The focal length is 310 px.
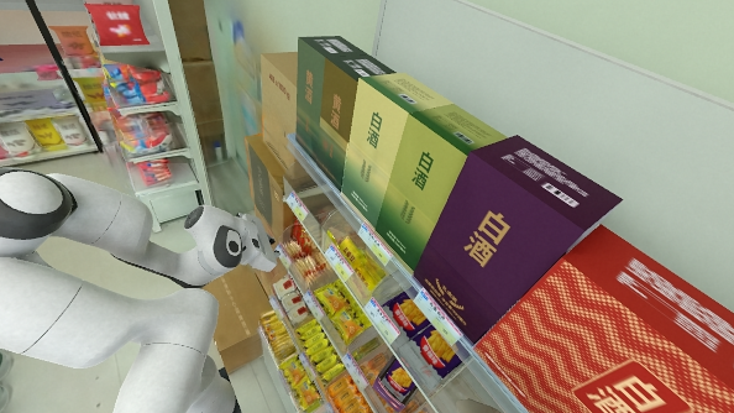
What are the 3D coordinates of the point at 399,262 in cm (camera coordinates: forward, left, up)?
(64.2, -6.8, -11.5)

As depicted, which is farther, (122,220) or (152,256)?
(152,256)

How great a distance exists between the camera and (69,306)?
0.432 metres

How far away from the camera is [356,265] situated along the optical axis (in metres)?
0.865

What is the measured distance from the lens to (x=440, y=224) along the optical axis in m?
0.504

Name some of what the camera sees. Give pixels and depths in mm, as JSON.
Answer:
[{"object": "purple gift box", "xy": [467, 251], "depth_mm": 474}, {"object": "dark green gift box", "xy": [310, 80], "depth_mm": 708}]

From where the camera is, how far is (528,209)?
0.376 meters

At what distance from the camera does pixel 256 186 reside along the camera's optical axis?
1360 millimetres

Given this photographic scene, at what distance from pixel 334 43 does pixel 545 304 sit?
25.70 inches

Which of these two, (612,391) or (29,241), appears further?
(29,241)

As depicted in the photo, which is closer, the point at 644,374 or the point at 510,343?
the point at 644,374

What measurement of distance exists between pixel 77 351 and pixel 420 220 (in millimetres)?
544

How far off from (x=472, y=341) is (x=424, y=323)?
11.11 inches

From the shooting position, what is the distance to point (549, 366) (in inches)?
16.60

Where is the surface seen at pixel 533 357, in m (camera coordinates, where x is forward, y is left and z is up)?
(0.439, -0.233, -0.212)

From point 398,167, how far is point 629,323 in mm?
365

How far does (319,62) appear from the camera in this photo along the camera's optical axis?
65.5 centimetres

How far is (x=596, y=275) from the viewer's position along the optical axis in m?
0.348
